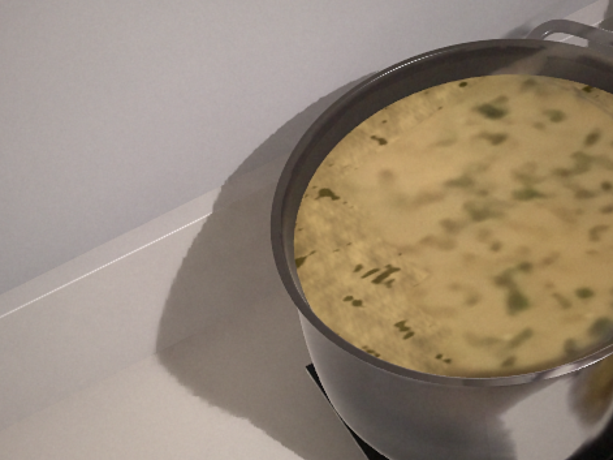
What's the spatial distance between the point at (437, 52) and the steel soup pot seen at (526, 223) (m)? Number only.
0.13

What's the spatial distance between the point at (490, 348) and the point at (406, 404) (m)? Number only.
0.05

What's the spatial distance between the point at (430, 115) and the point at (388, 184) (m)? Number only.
0.06

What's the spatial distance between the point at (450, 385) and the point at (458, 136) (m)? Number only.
0.19

